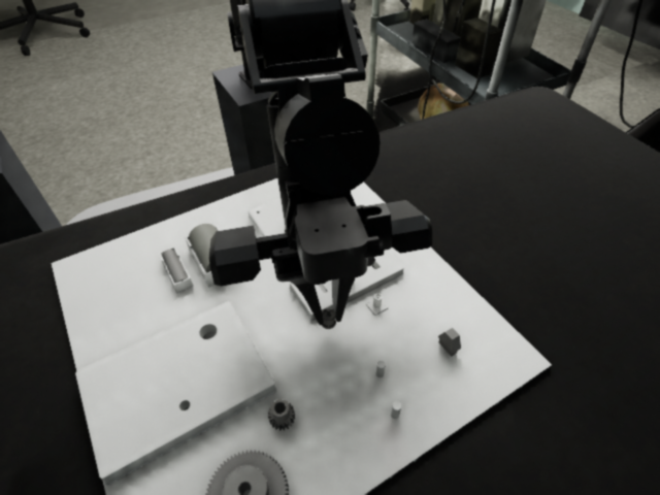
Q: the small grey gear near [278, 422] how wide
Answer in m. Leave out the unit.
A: 0.022
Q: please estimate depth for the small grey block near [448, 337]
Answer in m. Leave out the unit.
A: 0.414
